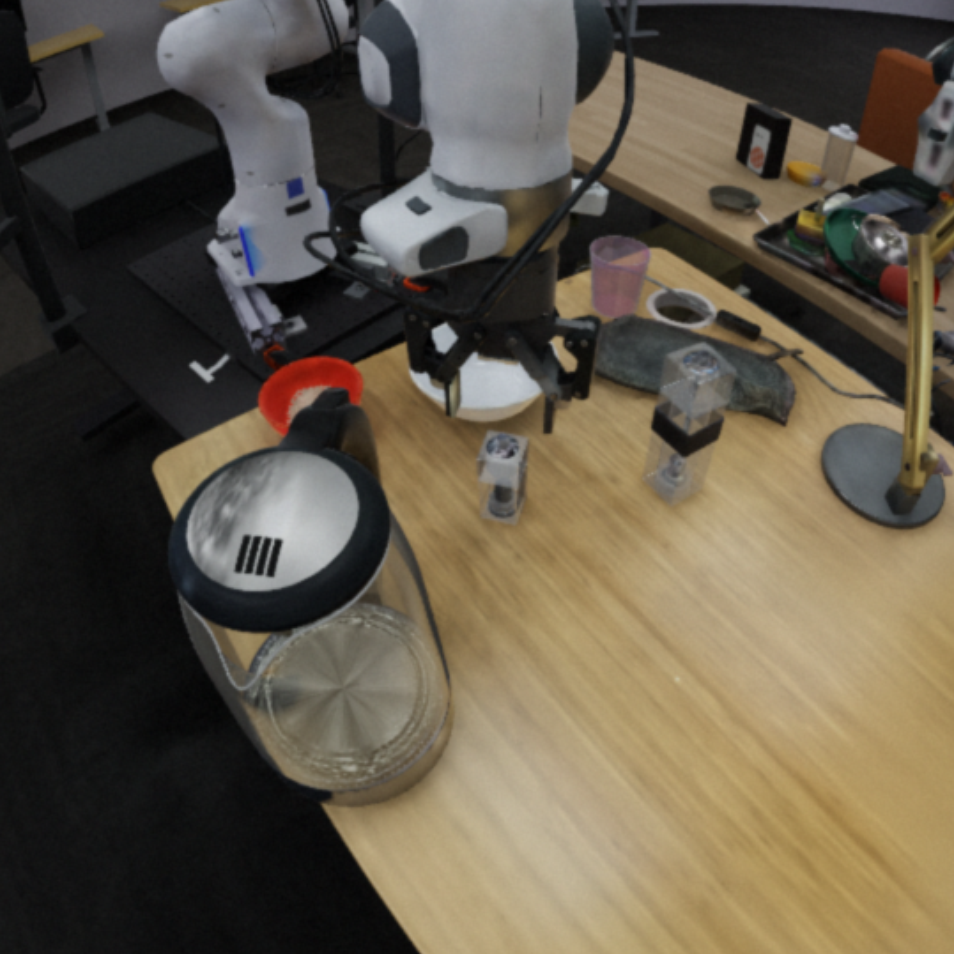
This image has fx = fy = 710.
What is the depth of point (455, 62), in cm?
32.8
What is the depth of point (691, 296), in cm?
91.9
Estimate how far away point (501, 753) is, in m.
0.50
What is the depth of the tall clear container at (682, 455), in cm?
63.8
